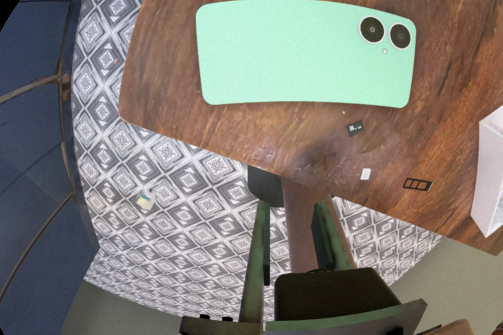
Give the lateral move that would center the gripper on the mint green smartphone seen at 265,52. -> 1.6 centimetres to the left
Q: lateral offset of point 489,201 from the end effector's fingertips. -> 28.8 centimetres to the right
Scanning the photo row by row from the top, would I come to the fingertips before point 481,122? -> nope
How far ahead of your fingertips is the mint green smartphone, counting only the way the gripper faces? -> 6.0 centimetres
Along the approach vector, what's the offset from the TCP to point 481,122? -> 7.0 centimetres
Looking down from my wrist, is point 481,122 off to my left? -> nope
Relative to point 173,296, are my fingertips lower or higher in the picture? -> higher
